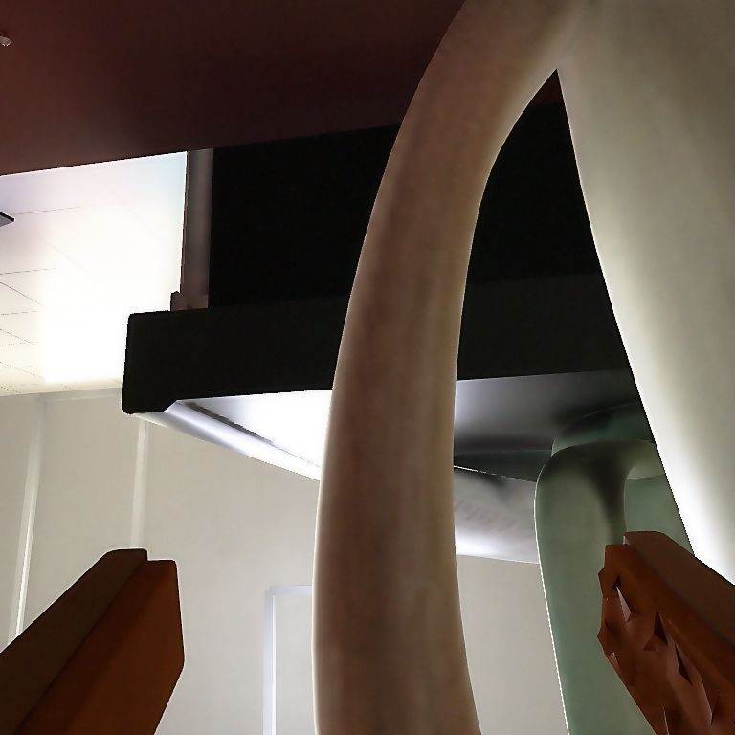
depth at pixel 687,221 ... 8.1 cm.
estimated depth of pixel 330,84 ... 20.0 cm.
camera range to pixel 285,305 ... 23.3 cm.
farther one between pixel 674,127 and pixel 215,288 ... Pixel 215,288.
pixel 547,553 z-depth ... 21.2 cm.
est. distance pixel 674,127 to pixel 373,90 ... 14.1 cm.
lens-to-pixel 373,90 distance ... 20.4 cm.
